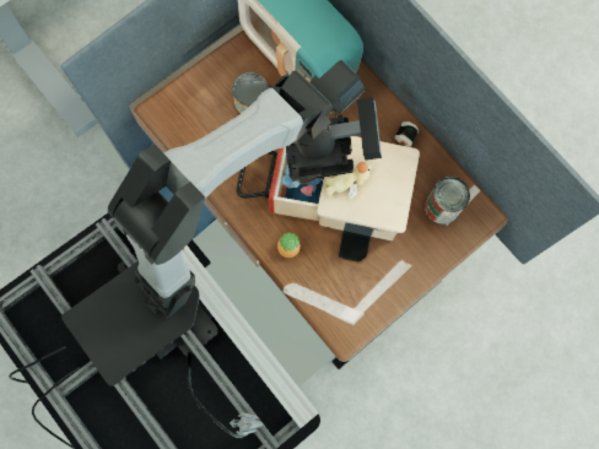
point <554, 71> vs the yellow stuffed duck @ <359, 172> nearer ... the yellow stuffed duck @ <359, 172>
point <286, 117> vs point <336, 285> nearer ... point <286, 117>
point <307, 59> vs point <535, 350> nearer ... point <307, 59>
